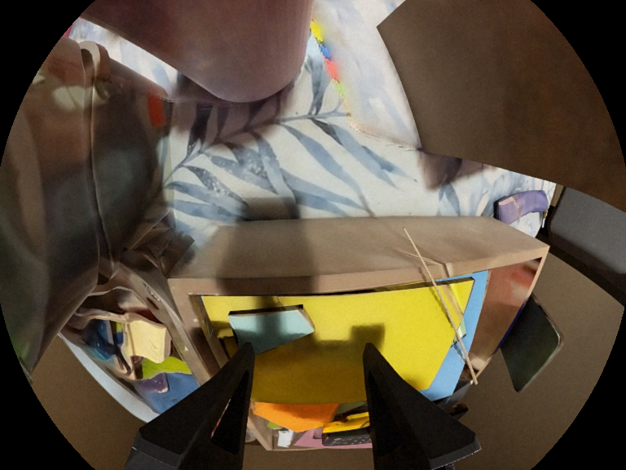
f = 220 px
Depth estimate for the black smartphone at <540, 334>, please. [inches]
Depth: 4.1 inches.
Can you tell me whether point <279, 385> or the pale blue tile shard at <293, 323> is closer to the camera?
The pale blue tile shard at <293, 323> is closest.
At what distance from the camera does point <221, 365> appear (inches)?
Looks like 4.9 inches.
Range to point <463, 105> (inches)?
Maybe 3.7 inches.
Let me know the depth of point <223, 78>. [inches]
About 3.0 inches from the camera.
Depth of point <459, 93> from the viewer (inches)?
Depth: 3.6 inches.
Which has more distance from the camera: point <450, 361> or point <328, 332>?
Point <450, 361> is further away.
